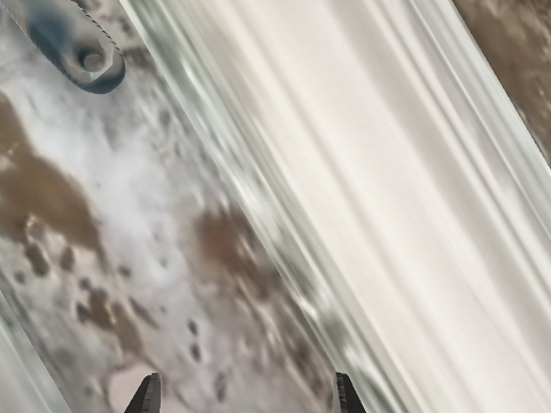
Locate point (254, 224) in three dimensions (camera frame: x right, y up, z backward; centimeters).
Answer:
(-0.9, -0.8, -28.1)

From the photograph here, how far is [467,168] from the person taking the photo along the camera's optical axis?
0.277 metres

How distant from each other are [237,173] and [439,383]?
12.1 cm

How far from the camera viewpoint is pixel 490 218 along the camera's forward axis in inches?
10.89

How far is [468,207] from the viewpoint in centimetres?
27.4

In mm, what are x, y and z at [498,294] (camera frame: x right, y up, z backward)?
(91, -36, -269)

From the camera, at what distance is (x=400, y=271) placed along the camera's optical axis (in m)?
0.267

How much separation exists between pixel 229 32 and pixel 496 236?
141mm

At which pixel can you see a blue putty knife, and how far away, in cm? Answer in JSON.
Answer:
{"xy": [69, 31], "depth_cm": 26.9}

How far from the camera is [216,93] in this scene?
0.893 ft

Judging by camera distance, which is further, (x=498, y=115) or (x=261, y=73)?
(x=498, y=115)

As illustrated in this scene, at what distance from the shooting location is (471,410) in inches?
10.54

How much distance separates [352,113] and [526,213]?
88 millimetres

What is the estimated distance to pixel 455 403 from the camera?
0.889 ft

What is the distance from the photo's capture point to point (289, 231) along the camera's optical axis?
10.73 inches

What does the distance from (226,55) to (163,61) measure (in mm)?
27

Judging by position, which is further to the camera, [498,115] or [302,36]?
[498,115]
